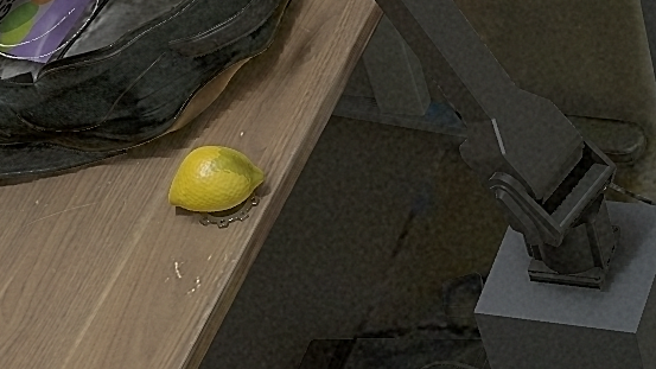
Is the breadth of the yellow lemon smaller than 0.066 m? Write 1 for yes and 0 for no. 0
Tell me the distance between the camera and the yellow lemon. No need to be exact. 1.7 m
